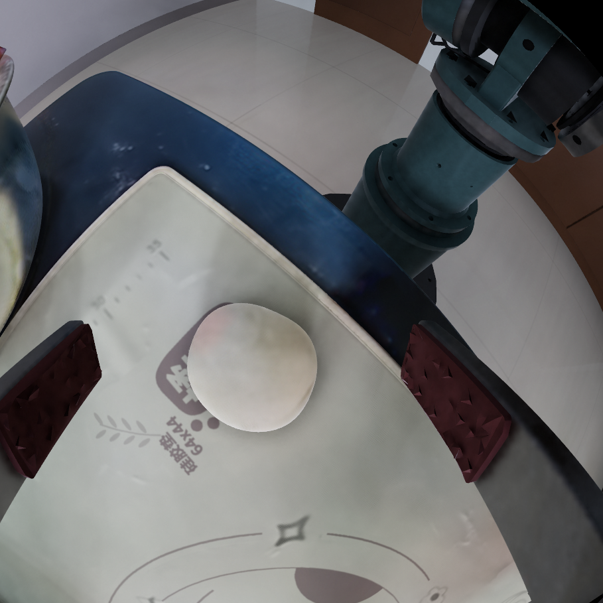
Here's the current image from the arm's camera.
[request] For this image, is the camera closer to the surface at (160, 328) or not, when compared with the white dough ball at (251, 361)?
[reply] No.
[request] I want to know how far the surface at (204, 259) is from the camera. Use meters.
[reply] 0.171 m.
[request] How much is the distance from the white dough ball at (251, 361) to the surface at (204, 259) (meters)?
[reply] 0.077 m.
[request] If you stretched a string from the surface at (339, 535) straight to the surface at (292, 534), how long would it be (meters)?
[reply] 0.029 m.
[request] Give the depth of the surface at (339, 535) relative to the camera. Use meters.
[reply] 0.140 m.
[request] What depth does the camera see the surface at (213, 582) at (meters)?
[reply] 0.119 m.
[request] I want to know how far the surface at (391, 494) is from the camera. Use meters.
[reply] 0.151 m.
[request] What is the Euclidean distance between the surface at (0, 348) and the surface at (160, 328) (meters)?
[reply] 0.131 m.
